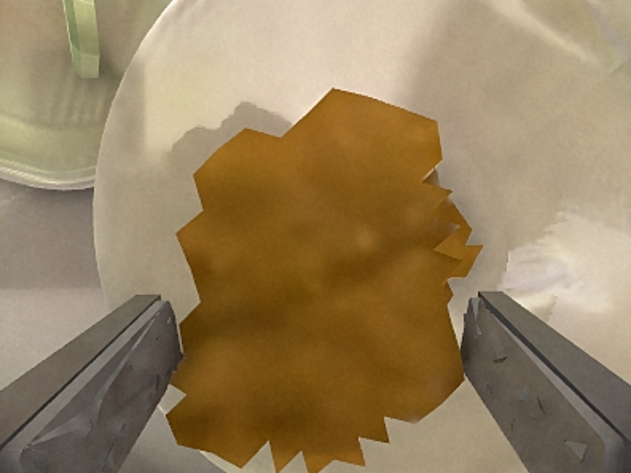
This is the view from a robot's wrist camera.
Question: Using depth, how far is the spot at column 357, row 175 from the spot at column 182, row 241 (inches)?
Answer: Best guess: 1.3 inches.

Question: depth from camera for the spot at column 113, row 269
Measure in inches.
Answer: 3.9 inches.

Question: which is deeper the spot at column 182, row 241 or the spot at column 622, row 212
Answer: I think the spot at column 622, row 212.

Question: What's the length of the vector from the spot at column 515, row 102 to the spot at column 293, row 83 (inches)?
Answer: ~2.8 inches

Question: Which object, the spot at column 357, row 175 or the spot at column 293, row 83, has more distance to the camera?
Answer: The farther one is the spot at column 293, row 83.

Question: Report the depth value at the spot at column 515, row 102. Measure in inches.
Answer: I'd say 5.3 inches.

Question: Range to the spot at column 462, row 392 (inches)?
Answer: That's 4.8 inches.

